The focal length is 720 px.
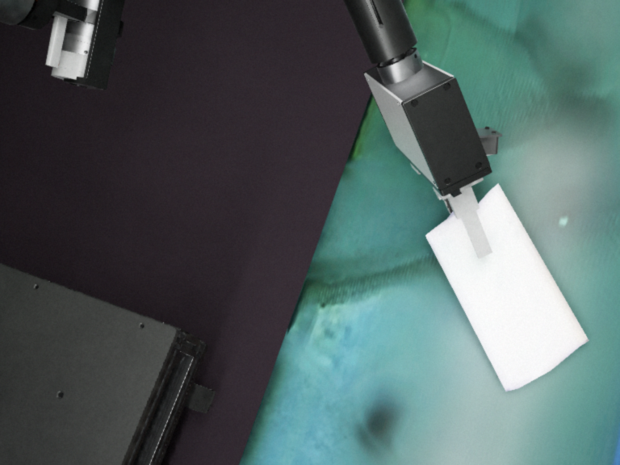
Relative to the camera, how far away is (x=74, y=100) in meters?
1.793

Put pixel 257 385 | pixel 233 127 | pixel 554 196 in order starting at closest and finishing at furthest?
pixel 554 196 < pixel 257 385 < pixel 233 127

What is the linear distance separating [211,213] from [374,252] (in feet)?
3.066

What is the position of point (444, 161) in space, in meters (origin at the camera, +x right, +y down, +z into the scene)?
(0.103, -0.055, 0.554)

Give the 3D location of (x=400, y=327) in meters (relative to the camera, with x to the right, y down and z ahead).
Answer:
(0.087, 0.090, 0.688)

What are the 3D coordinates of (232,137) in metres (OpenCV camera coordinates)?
(-0.177, -0.218, 1.657)

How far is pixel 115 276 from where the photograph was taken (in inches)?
63.32

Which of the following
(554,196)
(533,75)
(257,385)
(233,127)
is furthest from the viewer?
(233,127)

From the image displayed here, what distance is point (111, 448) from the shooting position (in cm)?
108.0

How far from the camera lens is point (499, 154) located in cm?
72.2

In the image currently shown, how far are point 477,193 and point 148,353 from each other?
621mm

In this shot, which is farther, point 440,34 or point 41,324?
point 41,324

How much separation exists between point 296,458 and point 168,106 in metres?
1.215

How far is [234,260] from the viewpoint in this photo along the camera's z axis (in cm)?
155.7

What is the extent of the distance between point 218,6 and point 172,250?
0.633 m

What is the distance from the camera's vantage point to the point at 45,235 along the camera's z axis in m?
1.684

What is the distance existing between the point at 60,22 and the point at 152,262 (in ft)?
2.908

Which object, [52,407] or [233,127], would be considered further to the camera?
[233,127]

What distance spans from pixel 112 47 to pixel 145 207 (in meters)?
0.901

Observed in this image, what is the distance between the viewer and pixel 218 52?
5.720ft

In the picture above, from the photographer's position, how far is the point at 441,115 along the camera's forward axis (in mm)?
540

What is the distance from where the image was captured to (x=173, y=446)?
145.5cm

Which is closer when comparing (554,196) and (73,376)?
(554,196)
